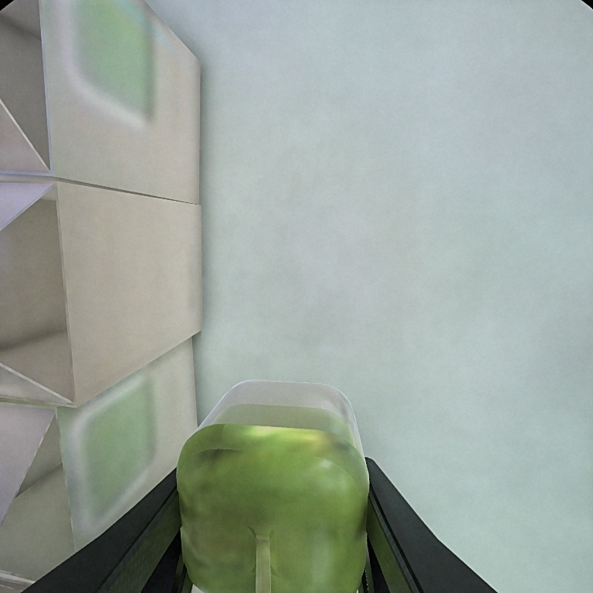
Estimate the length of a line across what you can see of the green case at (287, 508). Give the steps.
Real span ≈ 4.2 cm
Edges: (180, 508), (367, 508)
Apparent span = 367 - 180 = 187 px
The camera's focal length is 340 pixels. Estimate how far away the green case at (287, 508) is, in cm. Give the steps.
Depth = focal length · real span / apparent span = 340 · 4.2 / 187 = 7.6 cm
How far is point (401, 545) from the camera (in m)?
0.062
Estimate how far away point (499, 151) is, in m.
0.111
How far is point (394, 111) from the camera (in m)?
0.115
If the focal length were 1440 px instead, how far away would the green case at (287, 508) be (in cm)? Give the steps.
Depth = focal length · real span / apparent span = 1440 · 4.2 / 187 = 32.3 cm
